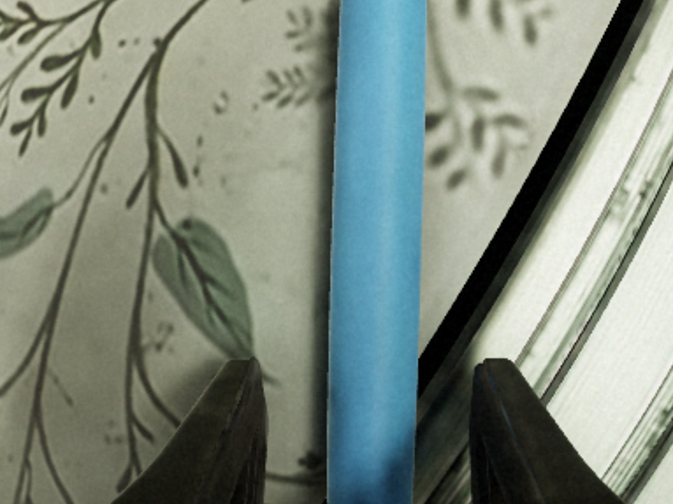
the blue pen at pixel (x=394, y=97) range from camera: 9.3 cm
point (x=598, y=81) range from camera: 11.9 cm
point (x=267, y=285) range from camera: 11.1 cm
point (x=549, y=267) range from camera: 10.9 cm
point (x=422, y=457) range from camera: 11.3 cm
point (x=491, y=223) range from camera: 10.8 cm
